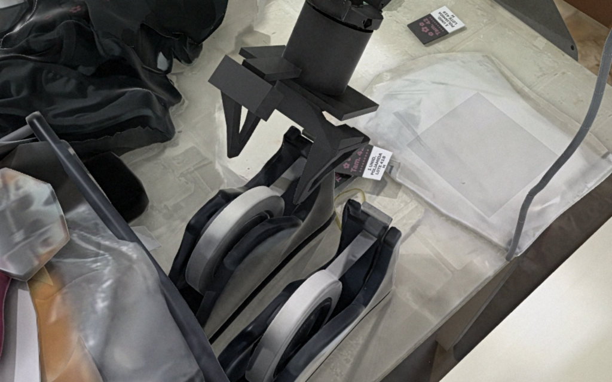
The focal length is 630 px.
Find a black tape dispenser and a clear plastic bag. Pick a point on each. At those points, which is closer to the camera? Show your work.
Black tape dispenser: pixel (278, 342), depth ≈ 44.6 cm
Clear plastic bag: pixel (464, 131), depth ≈ 70.0 cm
Compare the depths: 44.6 < 70.0
Closer to the camera: black tape dispenser
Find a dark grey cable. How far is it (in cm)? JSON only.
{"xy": [591, 111], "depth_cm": 44.2}
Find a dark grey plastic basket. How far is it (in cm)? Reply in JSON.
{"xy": [109, 216], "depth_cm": 45.8}
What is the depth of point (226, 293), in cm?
52.0
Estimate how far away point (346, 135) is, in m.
0.478
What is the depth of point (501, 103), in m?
0.729
